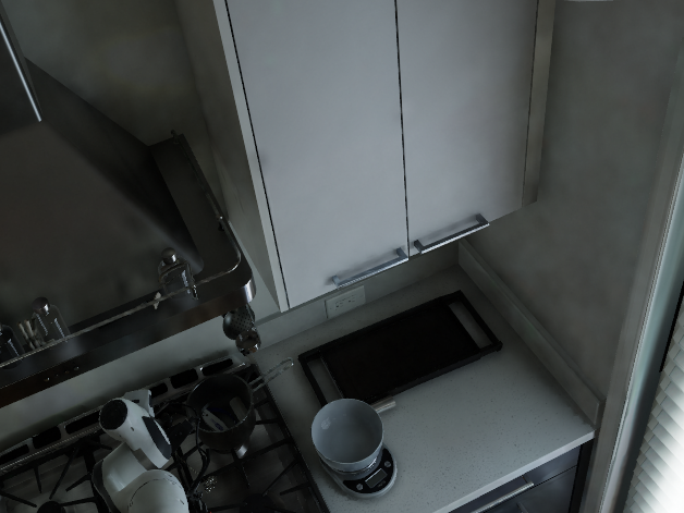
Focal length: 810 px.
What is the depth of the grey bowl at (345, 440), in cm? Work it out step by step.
Actual size ≈ 18.2 cm
Opposite edges: (346, 398), (346, 471)
Apparent size = 471 - 398 = 73 px
Depth = focal length * actual size / apparent size = 810 * 18.2 / 73 = 201.9 cm
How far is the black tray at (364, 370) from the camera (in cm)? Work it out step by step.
Actual size ≈ 51.8 cm
Opposite edges: (312, 388), (482, 319)
Apparent size = sqrt((482 - 312)^2 + (388 - 319)^2) = 183 px
Depth = focal length * actual size / apparent size = 810 * 51.8 / 183 = 229.3 cm
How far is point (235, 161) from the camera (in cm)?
162.5
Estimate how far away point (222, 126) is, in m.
1.621
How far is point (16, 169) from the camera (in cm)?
139.2
